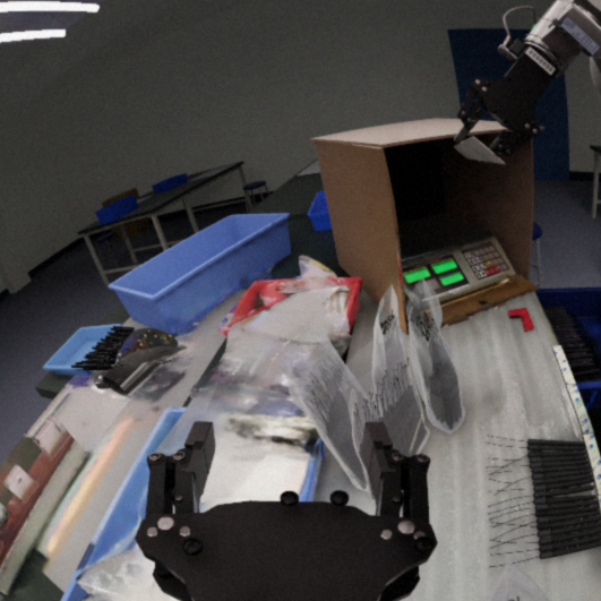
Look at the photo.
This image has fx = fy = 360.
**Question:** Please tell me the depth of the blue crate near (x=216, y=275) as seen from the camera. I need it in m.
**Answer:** ~1.06m

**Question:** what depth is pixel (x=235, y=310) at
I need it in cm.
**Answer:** ~88cm

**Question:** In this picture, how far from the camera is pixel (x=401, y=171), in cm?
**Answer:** ~106cm

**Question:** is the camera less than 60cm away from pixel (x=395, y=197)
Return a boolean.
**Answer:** false

